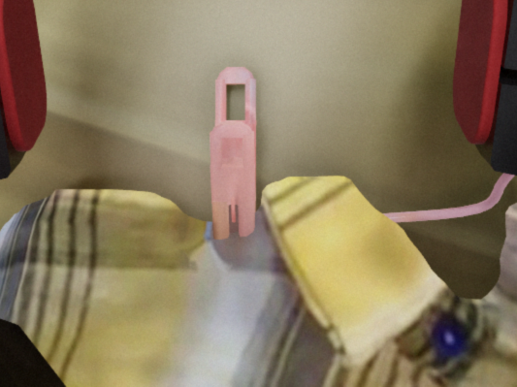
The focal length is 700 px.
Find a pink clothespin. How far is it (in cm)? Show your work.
Position in the image: (241, 212)
Endpoints: (232, 66), (232, 232)
Apparent span = 232 - 66 = 166 px
Physical span ≈ 5.9 cm
Distance = focal length * physical span / apparent span = 700 * 5.9 / 166 = 24.9 cm
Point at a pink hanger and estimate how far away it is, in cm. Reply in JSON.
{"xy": [458, 212], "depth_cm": 24.5}
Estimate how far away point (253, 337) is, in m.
0.24
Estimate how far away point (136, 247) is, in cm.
24.0
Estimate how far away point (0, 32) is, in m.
0.13
